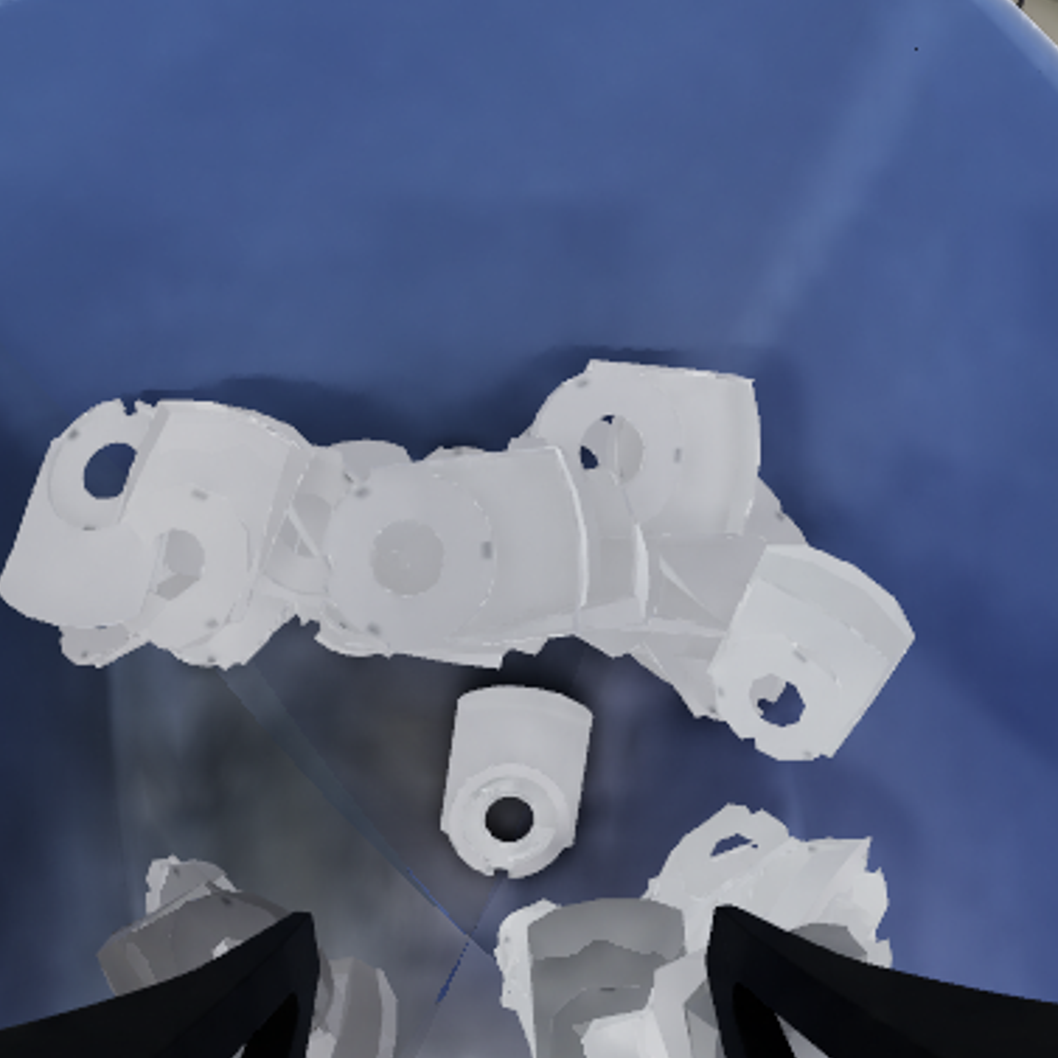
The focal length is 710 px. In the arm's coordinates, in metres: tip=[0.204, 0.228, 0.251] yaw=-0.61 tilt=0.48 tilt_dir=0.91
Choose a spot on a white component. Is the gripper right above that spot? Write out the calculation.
White component: at (554, 851)
Where the gripper would land: (486, 837)
Offset right in the image ≈ 0.029 m
Offset up in the image ≈ -0.007 m
Image right, in the arm's axes = (cos(yaw), sin(yaw)) = (cos(-0.61), sin(-0.61)) = (0.820, -0.573)
Image up, in the arm's axes = (-sin(yaw), cos(yaw)) = (0.573, 0.820)
Move = offset right · image right + offset up · image up = 0.029 · (0.820, -0.573) + (-0.007) · (0.573, 0.820) = (0.020, -0.022) m
New position = tip + move = (0.204, 0.228) + (0.020, -0.022) = (0.224, 0.206) m
Distance to move = √(0.020² + (-0.022)²) = 0.030 m
Lined up (within 0.02 m)? 0.030 ≥ 0.02, so no
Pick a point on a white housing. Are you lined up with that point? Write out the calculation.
White housing: at (523, 739)
Where the gripper would land: (486, 837)
Offset right in the image ≈ 0.016 m
Offset up in the image ≈ 0.044 m
Image right, in the arm's axes = (cos(yaw), sin(yaw)) = (cos(-0.61), sin(-0.61)) = (0.820, -0.573)
Image up, in the arm's axes = (-sin(yaw), cos(yaw)) = (0.573, 0.820)
Move = offset right · image right + offset up · image up = 0.016 · (0.820, -0.573) + 0.044 · (0.573, 0.820) = (0.038, 0.027) m
New position = tip + move = (0.204, 0.228) + (0.038, 0.027) = (0.242, 0.255) m
Distance to move = √(0.038² + 0.027²) = 0.047 m
Lined up (within 0.02 m)? 0.047 ≥ 0.02, so no
